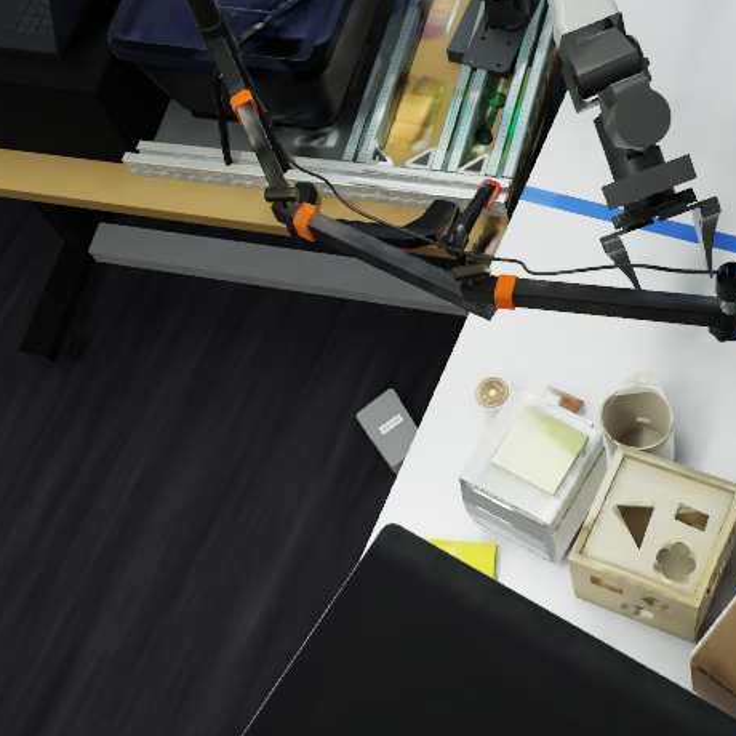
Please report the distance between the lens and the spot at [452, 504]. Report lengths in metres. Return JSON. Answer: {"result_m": 1.41}
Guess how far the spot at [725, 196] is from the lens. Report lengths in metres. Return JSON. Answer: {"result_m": 1.52}
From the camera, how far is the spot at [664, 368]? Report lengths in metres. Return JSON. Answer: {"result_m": 1.43}
